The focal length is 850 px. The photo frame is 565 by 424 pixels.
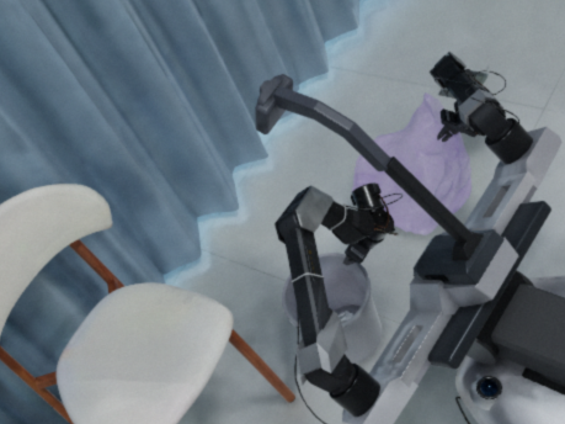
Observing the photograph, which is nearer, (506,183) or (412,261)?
(506,183)

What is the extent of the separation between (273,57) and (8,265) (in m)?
1.141

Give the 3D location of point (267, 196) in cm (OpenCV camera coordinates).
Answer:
(-4.7, -4.8, 268.4)

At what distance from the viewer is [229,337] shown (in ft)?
6.277

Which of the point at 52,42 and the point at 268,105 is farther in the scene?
the point at 52,42

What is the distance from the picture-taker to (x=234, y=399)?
2.304m

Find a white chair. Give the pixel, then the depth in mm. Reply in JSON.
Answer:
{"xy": [126, 404], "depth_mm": 1859}

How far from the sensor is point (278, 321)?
7.889 feet

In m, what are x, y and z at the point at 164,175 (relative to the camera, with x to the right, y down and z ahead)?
(-0.348, -0.107, 2.505)

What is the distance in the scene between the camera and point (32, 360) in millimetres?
2097

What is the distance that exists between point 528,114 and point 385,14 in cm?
70.9

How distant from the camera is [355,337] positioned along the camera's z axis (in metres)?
2.135

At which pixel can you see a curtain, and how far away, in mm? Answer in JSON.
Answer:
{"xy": [118, 19], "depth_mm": 2041}

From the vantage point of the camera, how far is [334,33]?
115.88 inches

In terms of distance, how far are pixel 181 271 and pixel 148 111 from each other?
554 millimetres

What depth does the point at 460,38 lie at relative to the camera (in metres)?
2.814

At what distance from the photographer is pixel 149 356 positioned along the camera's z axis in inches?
75.86

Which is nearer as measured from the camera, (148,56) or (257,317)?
(148,56)

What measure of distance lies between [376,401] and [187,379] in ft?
1.442
